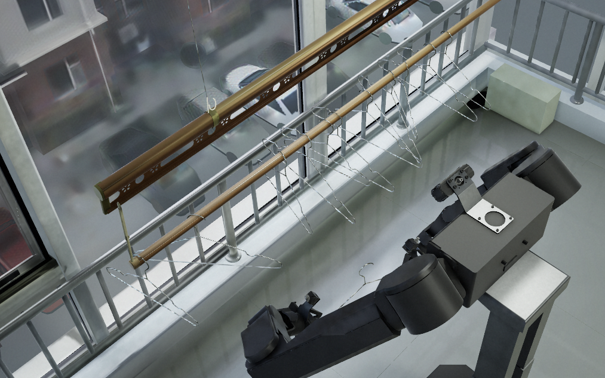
What's the difference between how far the pale green box at pixel <521, 90> is and how far the metal balcony railing at pixel <138, 316> is from the camera? Answer in a sentence. -> The difference in camera distance, the pale green box at pixel <521, 90> minus the metal balcony railing at pixel <138, 316>, is 0.78m.
So how far away from us is point <463, 167> in this picture? Tell me briefly. -> Point <463, 167> is at a depth of 1.45m.
What's the as-the-crow-flies distance from point <304, 190> to the tan hanging rod at pixel <226, 195>? Answer in a sentence. -> The actual distance between point <304, 190> and the tan hanging rod at pixel <226, 195> is close to 1.28m.
Would you say the tan hanging rod at pixel <226, 195> lies more than 0.9m from where the camera is? Write 1 for yes and 0 for no. -> 1
For point <441, 54> and the overhead drying rack bar at pixel <203, 122>, which is farther from the camera? Answer in a sentence. -> Between point <441, 54> and the overhead drying rack bar at pixel <203, 122>, the more distant from the lens is point <441, 54>.
